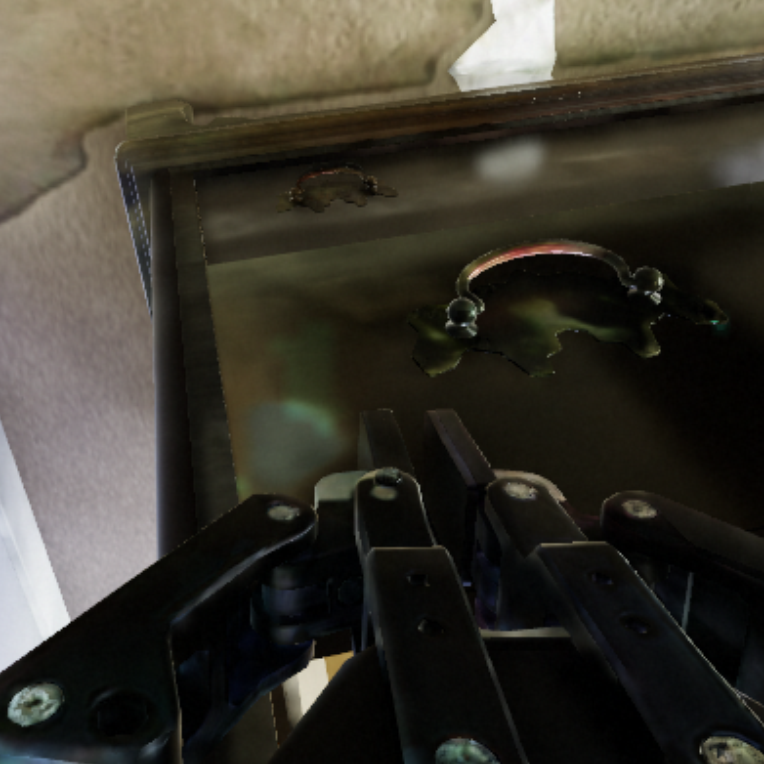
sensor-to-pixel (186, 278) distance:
0.466 meters
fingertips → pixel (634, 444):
0.060 meters
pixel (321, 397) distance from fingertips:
0.038 meters
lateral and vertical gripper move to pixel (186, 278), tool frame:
left: 0.089 meters and down: 0.024 meters
